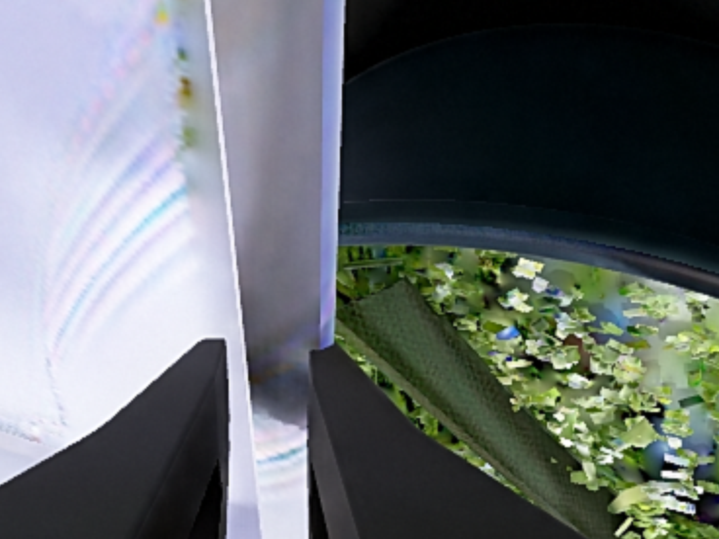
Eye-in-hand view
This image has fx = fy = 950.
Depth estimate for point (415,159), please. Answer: Approximately 31.2 cm
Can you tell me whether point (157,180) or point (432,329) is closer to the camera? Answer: Point (157,180)
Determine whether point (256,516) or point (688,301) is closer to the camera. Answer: Point (256,516)
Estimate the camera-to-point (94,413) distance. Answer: Approximately 19.4 cm
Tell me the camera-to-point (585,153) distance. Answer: Approximately 29.9 cm
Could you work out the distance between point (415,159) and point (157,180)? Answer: Approximately 18.8 cm
